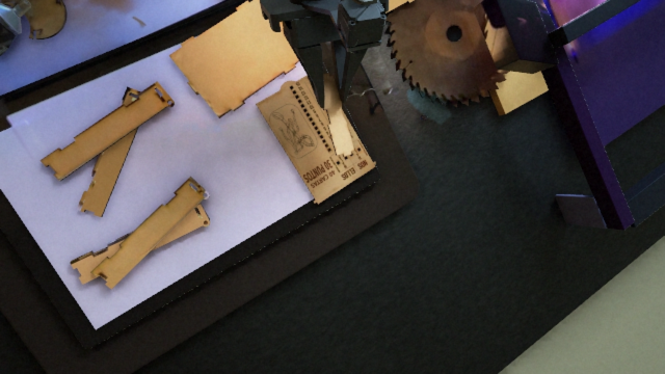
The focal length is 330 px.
Depth reading at the laser engraver at (533,36) in cm? Round it. Don't use digits. Answer: thirty-eight centimetres
What's the depth to the closed laptop at (97,336) in cm? Round it. Don't use digits. Answer: thirty-four centimetres
Quick one: depth of the spot at (349,286) in cm? Round it. Don't use digits. Answer: forty-three centimetres
Which would the camera see as farther away: the paper at (237,147) or the spot at (403,191)? Answer: the spot at (403,191)
Is the spot at (516,279) out past 20 centimetres from the camera? True or false? Answer: true
The spot at (584,63) and the spot at (206,292): which one is nearer to the camera? Answer: the spot at (206,292)
